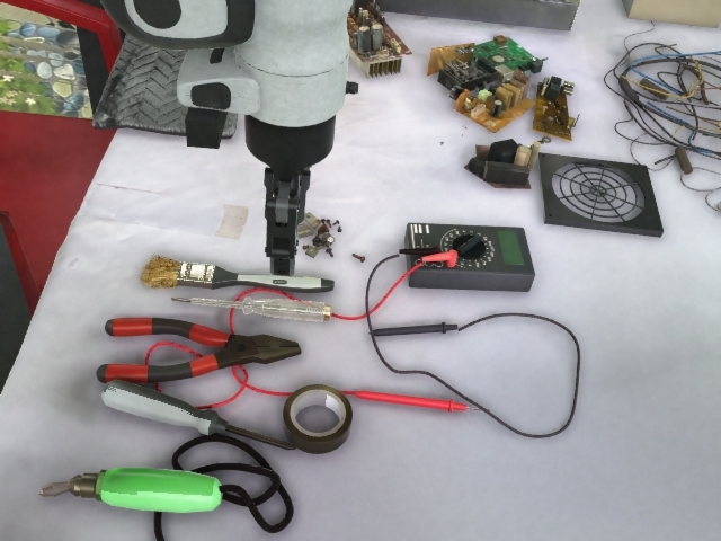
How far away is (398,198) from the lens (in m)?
0.95

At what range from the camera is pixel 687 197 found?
1.00 meters

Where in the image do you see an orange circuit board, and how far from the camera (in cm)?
[488,105], 110.0 cm

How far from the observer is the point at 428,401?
2.447ft

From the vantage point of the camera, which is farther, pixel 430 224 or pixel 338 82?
pixel 430 224

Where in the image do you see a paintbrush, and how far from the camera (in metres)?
[190,273], 0.827 metres

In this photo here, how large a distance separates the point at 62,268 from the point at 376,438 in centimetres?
37.5

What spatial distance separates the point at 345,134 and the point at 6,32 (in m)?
1.50

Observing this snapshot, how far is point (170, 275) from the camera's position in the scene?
0.82 meters

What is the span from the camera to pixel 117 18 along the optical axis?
0.56m

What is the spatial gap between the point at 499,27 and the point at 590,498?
0.80 metres

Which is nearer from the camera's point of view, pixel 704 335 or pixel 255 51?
pixel 255 51

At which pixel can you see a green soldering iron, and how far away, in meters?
(179, 496), 0.640 meters

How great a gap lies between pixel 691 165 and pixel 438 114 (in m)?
0.33

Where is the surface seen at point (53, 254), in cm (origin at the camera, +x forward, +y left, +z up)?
(119.9, 45.9, 2.4)

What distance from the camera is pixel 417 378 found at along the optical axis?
0.78m

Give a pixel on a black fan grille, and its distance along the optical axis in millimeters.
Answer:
(558,216), 941 millimeters

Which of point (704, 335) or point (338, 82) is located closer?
point (338, 82)

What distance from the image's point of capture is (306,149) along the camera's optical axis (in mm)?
647

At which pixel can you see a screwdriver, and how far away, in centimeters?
(113,392), 70.8 centimeters

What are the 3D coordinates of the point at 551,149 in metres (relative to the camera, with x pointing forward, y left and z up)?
(1.049, -0.250, 0.158)

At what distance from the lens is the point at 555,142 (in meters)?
1.06

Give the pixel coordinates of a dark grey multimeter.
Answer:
[448,260]
